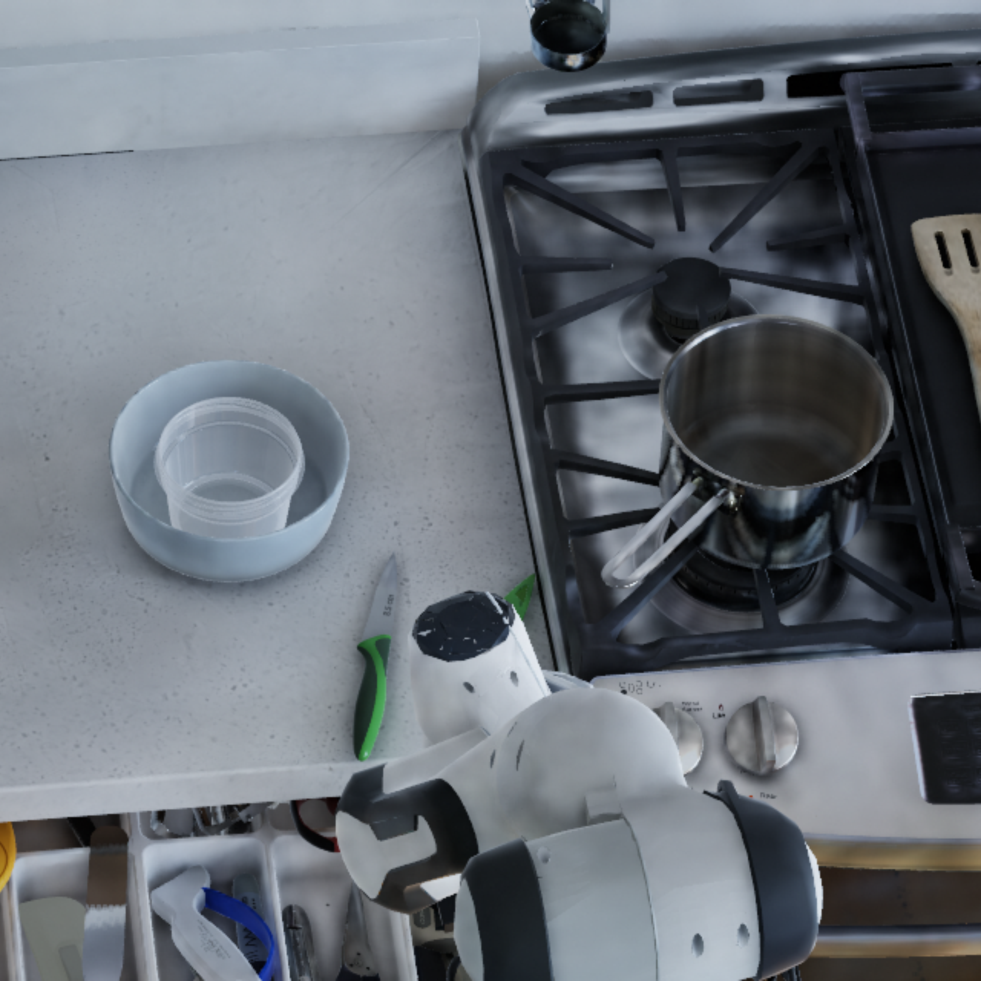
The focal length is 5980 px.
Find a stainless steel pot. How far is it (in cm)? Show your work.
Pixel: (797, 474)
Edge pixels: (729, 562), (804, 318)
Apparent size = sqrt((804 - 729)^2 + (562 - 318)^2) = 255 px
Actual size: about 19.1 cm
Depth = focal length * actual size / apparent size = 5980 * 19.1 / 255 = 447.9 cm
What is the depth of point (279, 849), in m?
4.400
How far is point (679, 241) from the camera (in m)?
4.682
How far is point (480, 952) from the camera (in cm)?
350.6
